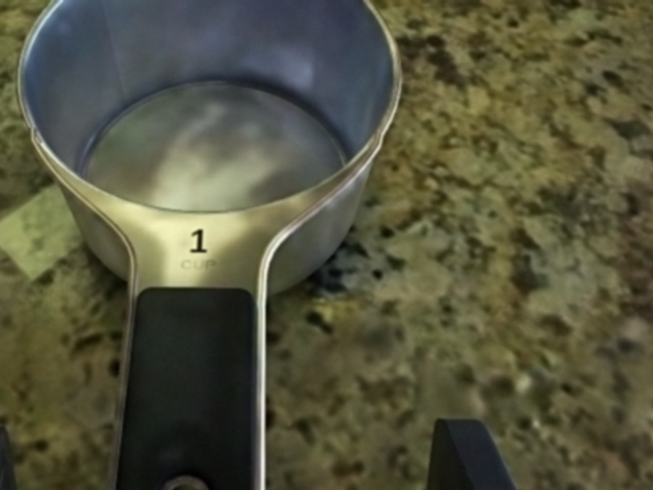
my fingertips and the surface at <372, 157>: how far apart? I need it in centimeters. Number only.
6.8
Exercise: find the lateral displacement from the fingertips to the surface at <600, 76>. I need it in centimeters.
11.5 to the right
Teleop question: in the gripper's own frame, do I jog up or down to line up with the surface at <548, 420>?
down
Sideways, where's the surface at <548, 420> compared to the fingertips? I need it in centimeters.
7.5 to the right
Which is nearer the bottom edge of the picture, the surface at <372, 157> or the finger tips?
the finger tips
